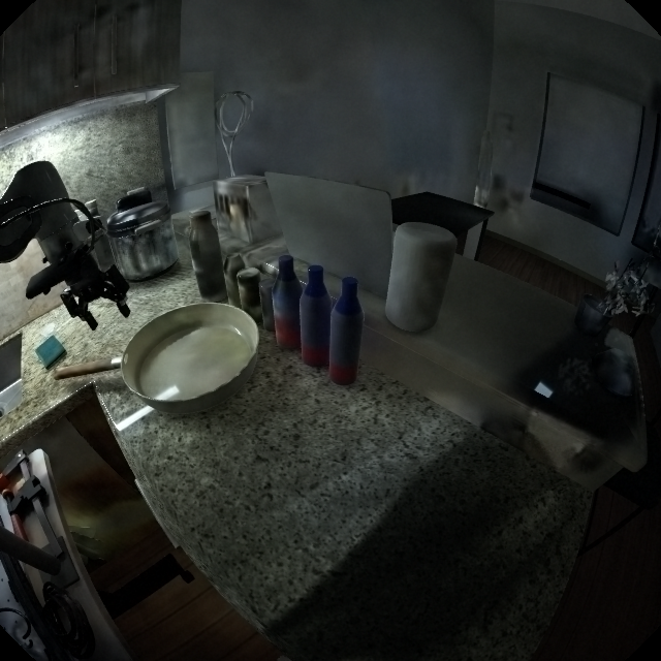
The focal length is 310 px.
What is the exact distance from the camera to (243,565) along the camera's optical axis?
29.5cm

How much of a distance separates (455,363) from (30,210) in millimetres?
598

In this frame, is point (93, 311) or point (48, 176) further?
point (93, 311)

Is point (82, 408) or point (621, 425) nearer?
point (621, 425)

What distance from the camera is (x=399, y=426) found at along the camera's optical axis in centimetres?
48.0

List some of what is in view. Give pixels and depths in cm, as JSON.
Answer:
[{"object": "pan", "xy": [160, 371], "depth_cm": 54.9}, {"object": "white cylinder", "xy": [419, 249], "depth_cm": 38.9}, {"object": "water bottle", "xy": [347, 367], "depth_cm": 51.7}]

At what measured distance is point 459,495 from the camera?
37.6 centimetres

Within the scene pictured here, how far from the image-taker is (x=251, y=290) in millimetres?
629

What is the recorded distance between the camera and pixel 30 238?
29.3cm

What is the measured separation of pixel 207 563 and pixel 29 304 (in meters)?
0.99

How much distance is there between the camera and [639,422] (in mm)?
303

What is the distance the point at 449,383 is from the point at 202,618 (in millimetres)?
1208

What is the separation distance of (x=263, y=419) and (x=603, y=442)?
1.790 ft

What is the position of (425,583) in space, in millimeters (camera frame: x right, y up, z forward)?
(119, -318, 278)

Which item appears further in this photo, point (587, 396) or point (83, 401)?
point (83, 401)

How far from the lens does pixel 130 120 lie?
721 millimetres

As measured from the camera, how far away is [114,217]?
28.68 inches

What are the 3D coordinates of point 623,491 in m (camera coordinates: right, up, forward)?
(0.811, -0.445, 0.477)
